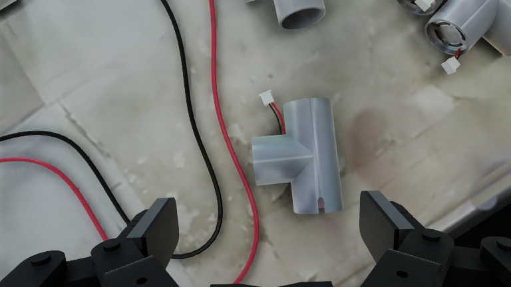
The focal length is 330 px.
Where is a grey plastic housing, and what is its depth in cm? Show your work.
Position in the image: (316, 169)
Endpoints: (288, 101), (301, 213)
Apparent size = √((301 - 288)² + (213 - 101)²) = 113 px
Actual size ≈ 7.3 cm
Depth = focal length · actual size / apparent size = 330 · 7.3 / 113 = 21.3 cm
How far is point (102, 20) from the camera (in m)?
0.25
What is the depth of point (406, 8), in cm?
23.9
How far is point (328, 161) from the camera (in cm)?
20.6
